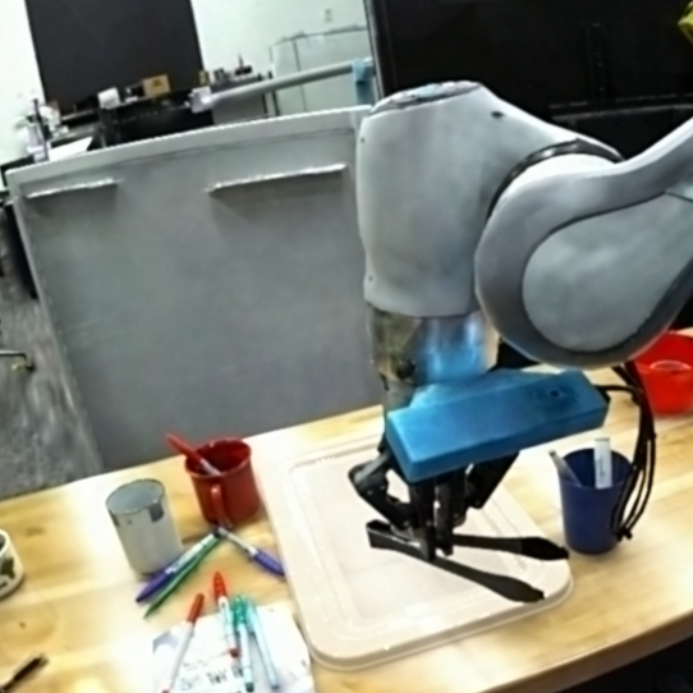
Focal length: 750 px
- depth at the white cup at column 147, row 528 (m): 0.80
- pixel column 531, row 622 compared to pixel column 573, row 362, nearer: pixel column 573, row 362
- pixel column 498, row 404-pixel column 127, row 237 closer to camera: pixel column 498, row 404
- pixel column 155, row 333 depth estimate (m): 2.22
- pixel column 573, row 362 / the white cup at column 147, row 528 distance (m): 0.59
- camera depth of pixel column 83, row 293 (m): 2.26
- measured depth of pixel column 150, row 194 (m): 2.02
